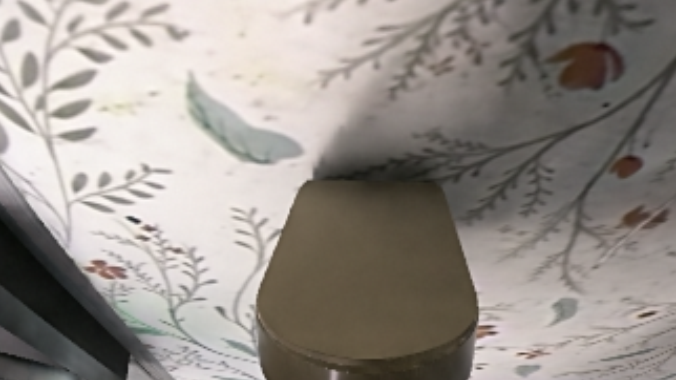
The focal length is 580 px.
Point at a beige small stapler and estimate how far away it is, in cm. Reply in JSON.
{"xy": [387, 288], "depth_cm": 7.1}
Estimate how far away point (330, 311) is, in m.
0.066
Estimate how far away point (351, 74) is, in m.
0.086
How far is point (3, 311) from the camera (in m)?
0.135
